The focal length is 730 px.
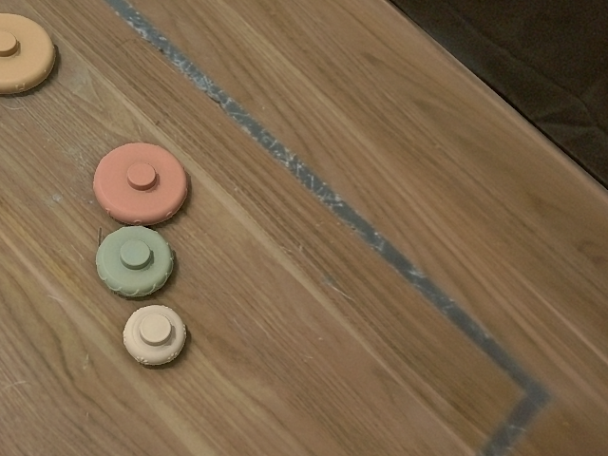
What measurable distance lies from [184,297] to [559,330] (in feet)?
1.198

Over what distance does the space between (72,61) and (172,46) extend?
0.104 metres

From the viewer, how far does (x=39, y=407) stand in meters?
0.586

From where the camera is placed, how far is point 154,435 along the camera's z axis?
1.949ft

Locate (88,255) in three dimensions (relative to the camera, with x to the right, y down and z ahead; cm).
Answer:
(-19.2, 2.4, 65.3)

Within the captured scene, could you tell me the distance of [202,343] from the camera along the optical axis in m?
0.638

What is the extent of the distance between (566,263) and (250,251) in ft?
1.084

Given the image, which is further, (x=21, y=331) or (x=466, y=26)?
(x=466, y=26)

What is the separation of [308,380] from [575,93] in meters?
0.420

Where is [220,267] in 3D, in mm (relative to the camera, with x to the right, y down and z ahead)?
(-77, 36, 674)

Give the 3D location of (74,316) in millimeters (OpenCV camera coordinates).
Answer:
(-196, 76, 625)

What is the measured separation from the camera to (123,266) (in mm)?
636

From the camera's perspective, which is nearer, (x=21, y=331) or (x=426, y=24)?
(x=21, y=331)

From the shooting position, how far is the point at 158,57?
0.769 meters

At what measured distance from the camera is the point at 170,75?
0.761 m

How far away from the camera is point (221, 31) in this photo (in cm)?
80.3

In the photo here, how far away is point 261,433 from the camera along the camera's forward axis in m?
0.613

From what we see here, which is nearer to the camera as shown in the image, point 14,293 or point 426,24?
point 14,293

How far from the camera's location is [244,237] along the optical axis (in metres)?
0.693

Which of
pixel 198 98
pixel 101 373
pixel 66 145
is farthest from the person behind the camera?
pixel 198 98

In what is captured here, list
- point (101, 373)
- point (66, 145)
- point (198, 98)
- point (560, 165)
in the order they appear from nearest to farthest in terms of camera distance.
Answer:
point (101, 373) → point (66, 145) → point (198, 98) → point (560, 165)

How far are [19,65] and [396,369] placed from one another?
1.510 ft

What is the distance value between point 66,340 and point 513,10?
1.805 ft
